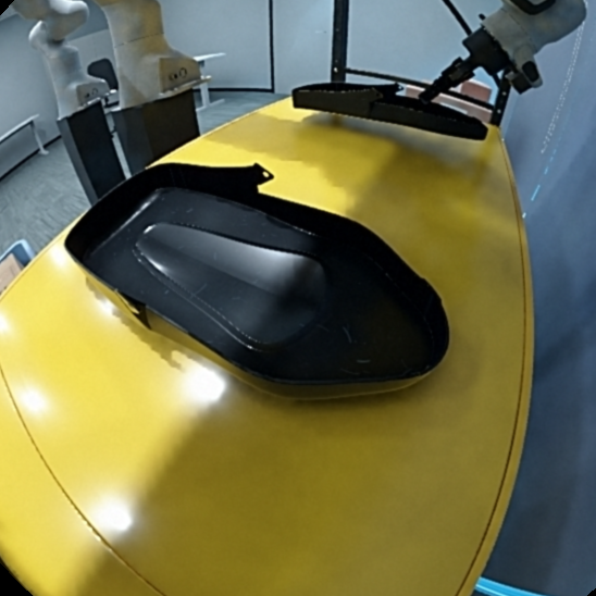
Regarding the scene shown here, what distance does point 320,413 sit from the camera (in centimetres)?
15.0

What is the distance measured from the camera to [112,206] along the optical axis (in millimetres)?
243

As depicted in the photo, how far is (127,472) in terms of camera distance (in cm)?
12.4

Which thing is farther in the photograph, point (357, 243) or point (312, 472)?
point (357, 243)

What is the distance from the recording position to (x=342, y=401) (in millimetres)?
153

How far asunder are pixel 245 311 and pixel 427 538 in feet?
0.58

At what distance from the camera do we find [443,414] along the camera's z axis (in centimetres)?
14.4

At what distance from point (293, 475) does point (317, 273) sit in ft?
0.43

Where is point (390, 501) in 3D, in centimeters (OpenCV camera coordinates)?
(4.7, 10.7, 11.7)

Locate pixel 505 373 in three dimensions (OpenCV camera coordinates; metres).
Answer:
(0.141, 0.053, 0.155)

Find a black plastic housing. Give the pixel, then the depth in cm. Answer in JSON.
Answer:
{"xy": [340, 98], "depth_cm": 33.6}

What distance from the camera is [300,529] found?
0.364ft

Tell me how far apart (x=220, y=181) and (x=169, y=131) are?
0.41 meters

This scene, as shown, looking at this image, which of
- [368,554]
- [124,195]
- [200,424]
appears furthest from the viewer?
[124,195]

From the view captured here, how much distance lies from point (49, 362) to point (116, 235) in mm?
142

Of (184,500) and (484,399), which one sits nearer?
(184,500)

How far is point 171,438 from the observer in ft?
0.46

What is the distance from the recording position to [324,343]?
17.0cm
